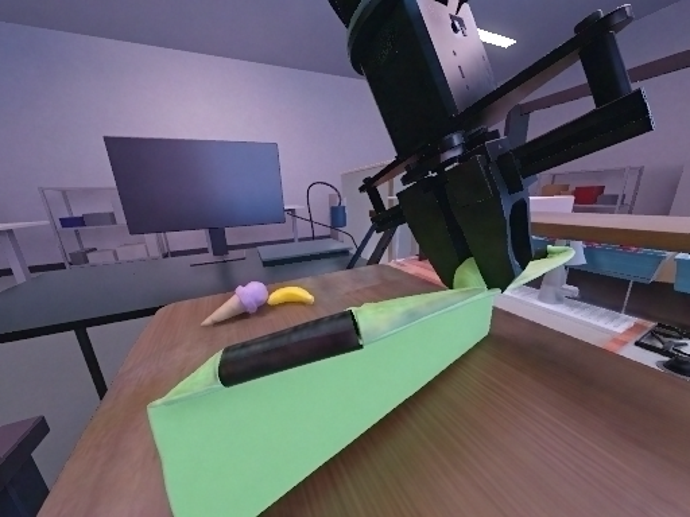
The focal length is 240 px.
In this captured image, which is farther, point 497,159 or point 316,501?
point 316,501

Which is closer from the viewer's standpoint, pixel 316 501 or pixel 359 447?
pixel 316 501

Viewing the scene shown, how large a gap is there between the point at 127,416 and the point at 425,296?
24.6cm

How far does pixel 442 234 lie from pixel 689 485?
0.200 m

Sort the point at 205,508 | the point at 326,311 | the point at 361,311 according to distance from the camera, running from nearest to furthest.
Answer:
the point at 361,311 < the point at 205,508 < the point at 326,311

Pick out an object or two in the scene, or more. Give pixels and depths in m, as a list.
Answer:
- yellow banana [286,294]: 0.363 m
- green cloth [363,354]: 0.141 m

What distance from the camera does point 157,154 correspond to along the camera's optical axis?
2.753ft

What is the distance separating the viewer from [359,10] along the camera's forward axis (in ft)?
0.259

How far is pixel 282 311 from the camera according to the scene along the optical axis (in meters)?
0.341

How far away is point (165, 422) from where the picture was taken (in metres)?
0.083

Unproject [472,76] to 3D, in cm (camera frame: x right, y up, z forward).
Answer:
(4.7, 6.8, 8.8)

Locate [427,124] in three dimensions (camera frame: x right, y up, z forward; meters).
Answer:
(0.030, 0.048, 0.085)

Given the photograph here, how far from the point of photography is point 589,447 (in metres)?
0.149

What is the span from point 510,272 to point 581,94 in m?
0.820

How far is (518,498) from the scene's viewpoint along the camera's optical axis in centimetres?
12.6

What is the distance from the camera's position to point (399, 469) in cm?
14.1

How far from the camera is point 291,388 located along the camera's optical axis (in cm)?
11.4

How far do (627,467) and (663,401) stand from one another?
0.086 meters
